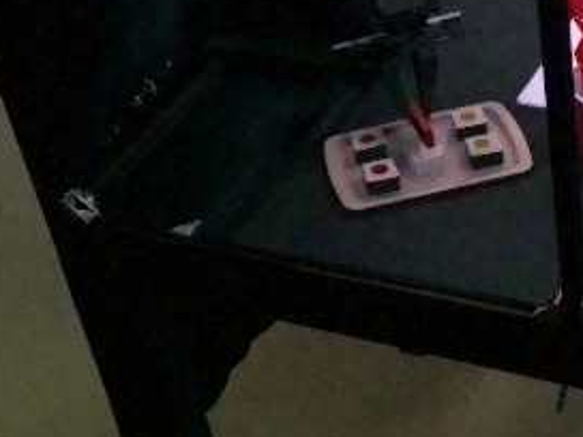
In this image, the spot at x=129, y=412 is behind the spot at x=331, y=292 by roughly 0.37 m.
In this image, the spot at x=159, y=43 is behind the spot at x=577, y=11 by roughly 0.31 m.
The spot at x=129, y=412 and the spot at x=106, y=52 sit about 0.47 m from each other.
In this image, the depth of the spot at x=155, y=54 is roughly 1.76 m.
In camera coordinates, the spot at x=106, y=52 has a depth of 1.62 m.
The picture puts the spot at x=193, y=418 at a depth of 1.76 m.
